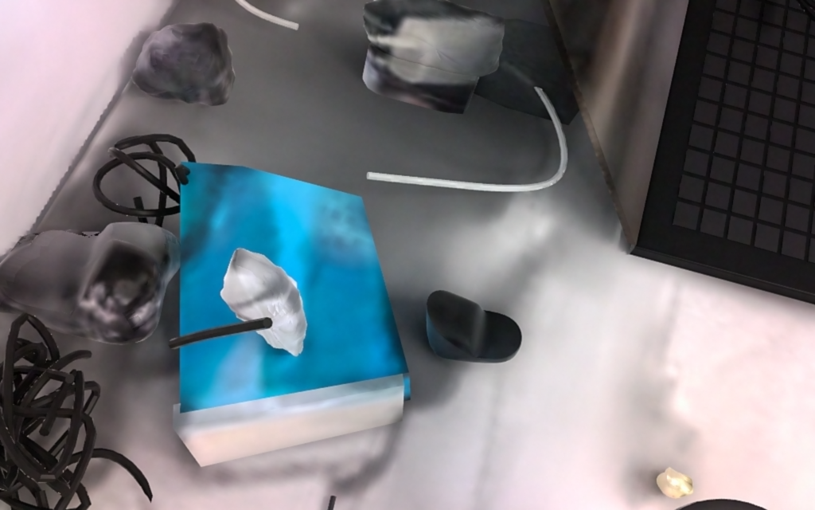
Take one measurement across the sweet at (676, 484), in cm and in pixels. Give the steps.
Actual size ≈ 2.2 cm
Opposite edges: (658, 476), (692, 492)
Apparent size = sqrt((692 - 658)^2 + (492 - 476)^2) = 38 px
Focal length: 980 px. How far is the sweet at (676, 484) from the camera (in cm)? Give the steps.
Distance from the camera = focal length * actual size / apparent size = 980 * 2.2 / 38 = 56.7 cm
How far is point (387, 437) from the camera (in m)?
0.564
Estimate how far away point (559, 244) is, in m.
0.643
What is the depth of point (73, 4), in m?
0.536
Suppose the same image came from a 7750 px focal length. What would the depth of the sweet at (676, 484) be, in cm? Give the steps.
Distance from the camera = focal length * actual size / apparent size = 7750 * 2.2 / 38 = 448.7 cm
